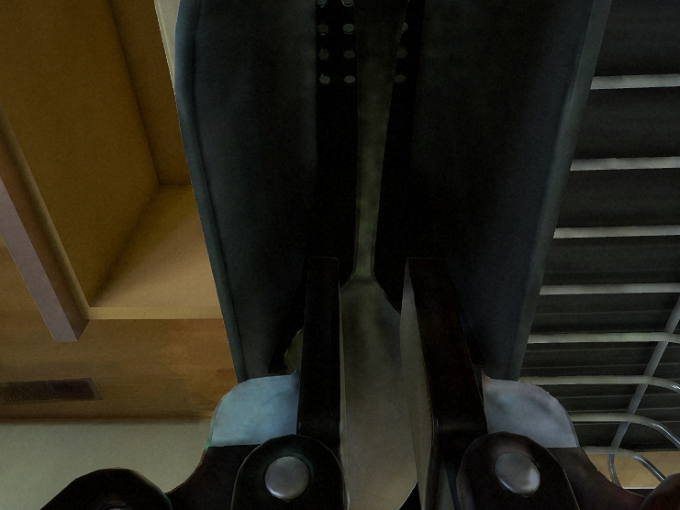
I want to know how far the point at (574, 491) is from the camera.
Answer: ~6.4cm
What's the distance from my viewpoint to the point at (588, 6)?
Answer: ~6.2cm
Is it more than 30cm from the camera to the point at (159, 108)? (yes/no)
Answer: Yes
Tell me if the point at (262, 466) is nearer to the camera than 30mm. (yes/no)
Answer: No
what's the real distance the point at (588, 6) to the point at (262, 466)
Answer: ~6.5cm
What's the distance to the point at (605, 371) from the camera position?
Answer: ~27.7cm
